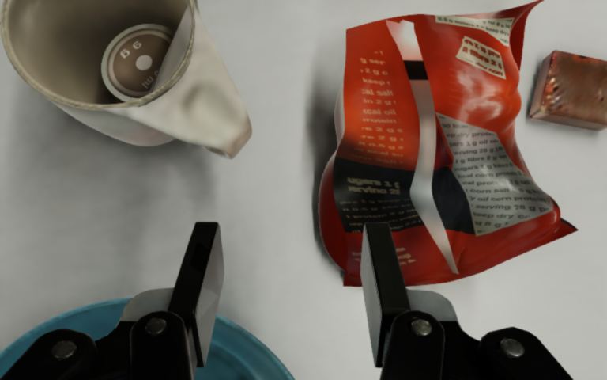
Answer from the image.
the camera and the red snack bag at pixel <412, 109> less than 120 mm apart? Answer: Nope
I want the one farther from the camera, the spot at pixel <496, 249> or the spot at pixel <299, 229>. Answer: The spot at pixel <299, 229> is deeper.
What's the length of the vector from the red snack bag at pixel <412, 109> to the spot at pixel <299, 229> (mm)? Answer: They're about 105 mm apart.
